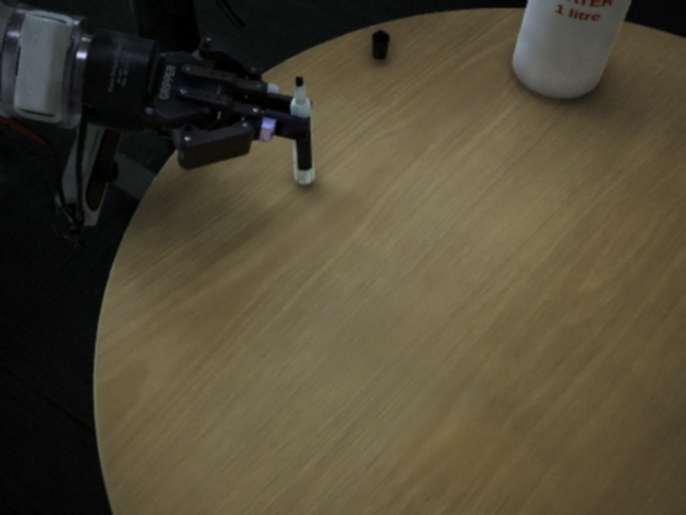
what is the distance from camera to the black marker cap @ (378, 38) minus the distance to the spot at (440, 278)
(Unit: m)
It's 0.130 metres farther away.
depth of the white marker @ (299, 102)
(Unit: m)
0.586 metres.
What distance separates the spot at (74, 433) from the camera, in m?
1.246 metres.
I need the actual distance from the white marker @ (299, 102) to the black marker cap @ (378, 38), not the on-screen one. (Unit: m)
It's about 0.201 metres.
